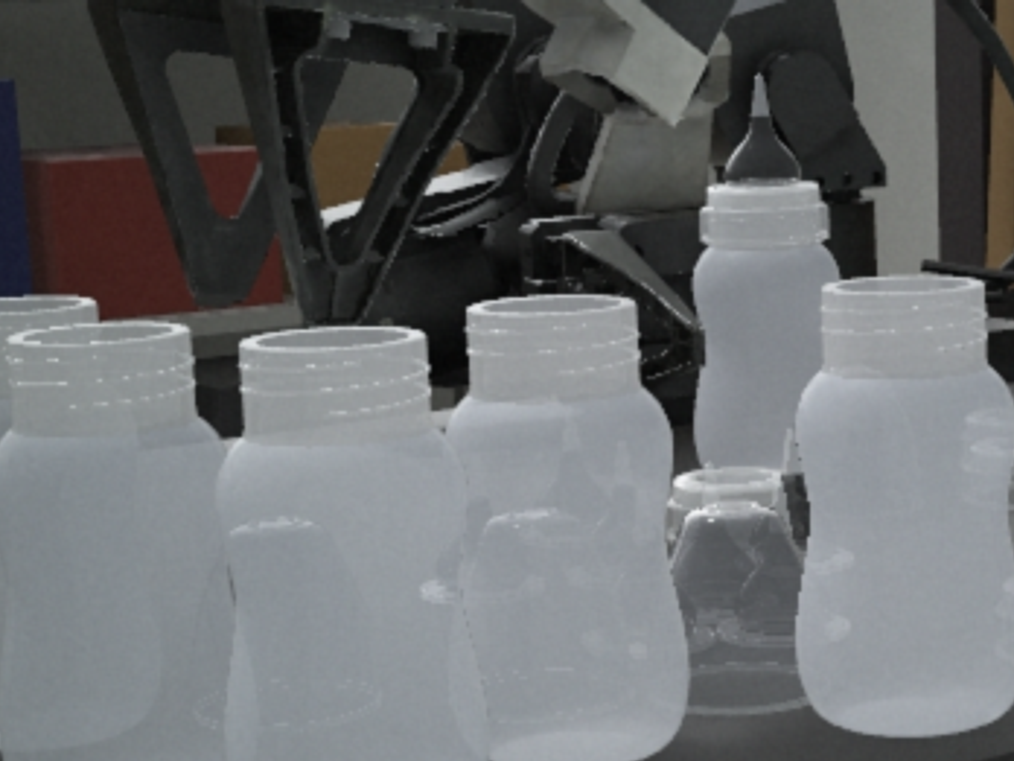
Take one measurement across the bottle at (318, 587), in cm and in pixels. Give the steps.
Real size ≈ 4.5 cm
Edge pixels: (233, 591), (460, 583)
Size in the image = √((460 − 233)² + (591 − 583)²) = 227 px
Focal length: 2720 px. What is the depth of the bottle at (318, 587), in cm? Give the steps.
Depth = focal length × real size / size in the image = 2720 × 4.5 / 227 = 53.9 cm
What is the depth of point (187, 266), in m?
0.65
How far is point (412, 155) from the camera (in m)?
0.61
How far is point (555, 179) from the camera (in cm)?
103.6
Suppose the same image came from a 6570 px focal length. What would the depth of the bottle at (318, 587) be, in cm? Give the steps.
Depth = focal length × real size / size in the image = 6570 × 4.5 / 227 = 130.2 cm
